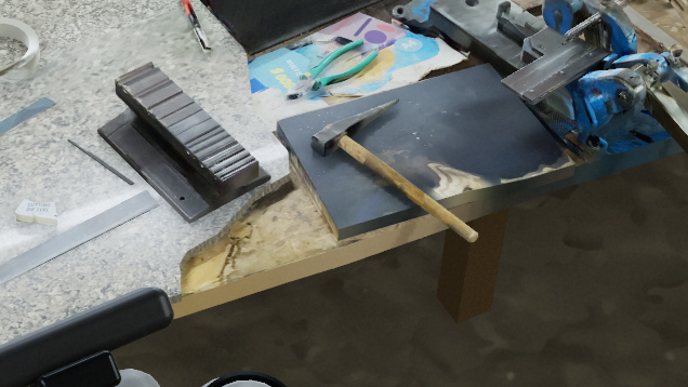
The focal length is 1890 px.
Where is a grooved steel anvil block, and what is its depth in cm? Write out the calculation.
Pixel: (199, 154)
Opposite edges: (114, 84), (232, 200)
Apparent size = sqrt((232 - 114)**2 + (200 - 84)**2) = 165 px
Real size ~ 21.2 cm
Depth = focal length * real size / apparent size = 1890 * 21.2 / 165 = 242.8 cm
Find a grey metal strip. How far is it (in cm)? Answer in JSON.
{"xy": [139, 204], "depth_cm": 227.6}
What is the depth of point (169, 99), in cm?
230.2
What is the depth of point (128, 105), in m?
2.326
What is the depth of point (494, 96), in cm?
240.3
